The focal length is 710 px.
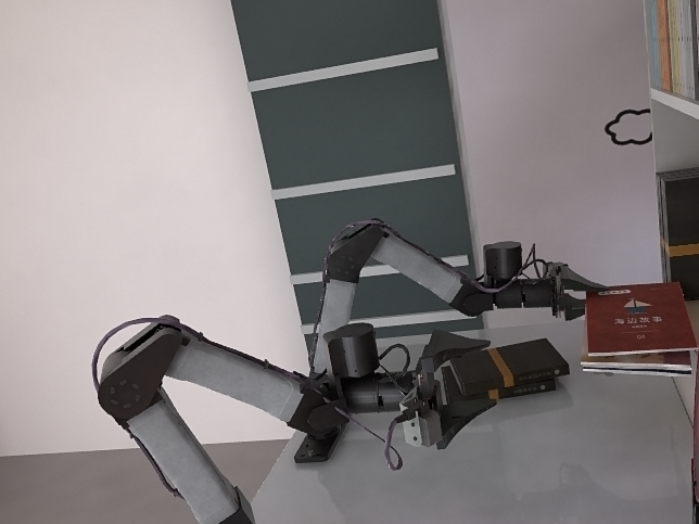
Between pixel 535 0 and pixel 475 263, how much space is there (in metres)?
0.94

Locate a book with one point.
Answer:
[522, 390]

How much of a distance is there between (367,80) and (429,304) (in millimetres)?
857

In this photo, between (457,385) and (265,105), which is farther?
(265,105)

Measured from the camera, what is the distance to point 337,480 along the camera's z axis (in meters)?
1.29

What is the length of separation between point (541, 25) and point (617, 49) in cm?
26.4

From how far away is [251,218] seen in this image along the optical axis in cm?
283.0

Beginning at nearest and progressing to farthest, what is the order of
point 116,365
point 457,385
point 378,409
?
point 116,365 → point 378,409 → point 457,385

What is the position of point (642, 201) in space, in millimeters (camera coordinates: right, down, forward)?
(1026, -214, 2449)

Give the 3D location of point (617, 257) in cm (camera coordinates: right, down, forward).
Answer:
(96.7, -1.6, 252.5)

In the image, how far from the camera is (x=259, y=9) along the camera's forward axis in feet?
8.40

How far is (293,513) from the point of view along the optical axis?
3.992 feet

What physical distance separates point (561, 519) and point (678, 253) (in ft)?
1.75

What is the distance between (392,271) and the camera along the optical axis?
8.849 ft

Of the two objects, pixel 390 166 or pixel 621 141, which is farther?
pixel 390 166

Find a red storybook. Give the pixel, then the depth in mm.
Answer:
(665,310), 1176 mm

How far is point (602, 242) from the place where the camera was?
2.52 metres

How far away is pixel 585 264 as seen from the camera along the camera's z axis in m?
2.56

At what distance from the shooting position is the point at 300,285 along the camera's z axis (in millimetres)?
2829
